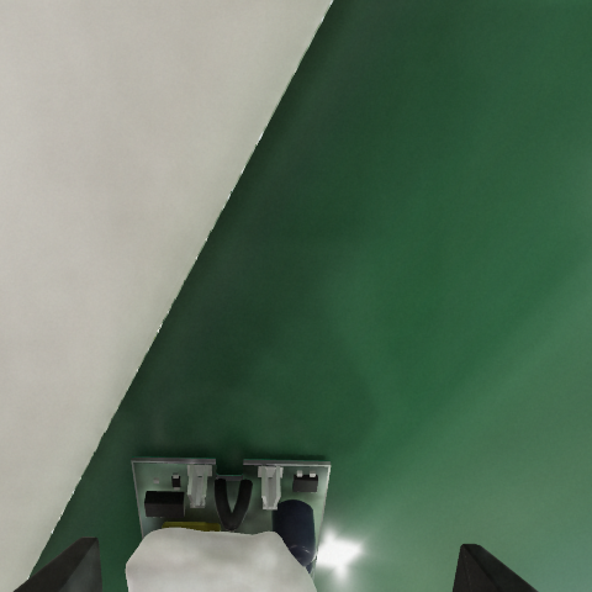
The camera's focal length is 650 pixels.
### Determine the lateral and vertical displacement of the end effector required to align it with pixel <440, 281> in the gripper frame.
0.024 m to the right; 0.050 m up

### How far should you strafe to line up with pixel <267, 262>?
0.002 m to the left

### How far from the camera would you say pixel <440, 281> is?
0.097 m

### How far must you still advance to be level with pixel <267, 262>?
0.005 m

